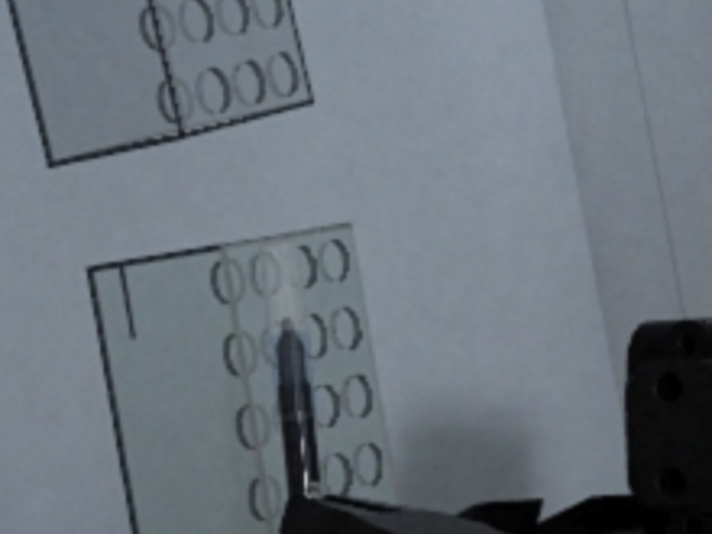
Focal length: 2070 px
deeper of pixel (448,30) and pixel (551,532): pixel (448,30)
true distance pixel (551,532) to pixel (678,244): 0.295 meters
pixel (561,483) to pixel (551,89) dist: 0.146 meters
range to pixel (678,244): 0.757 meters
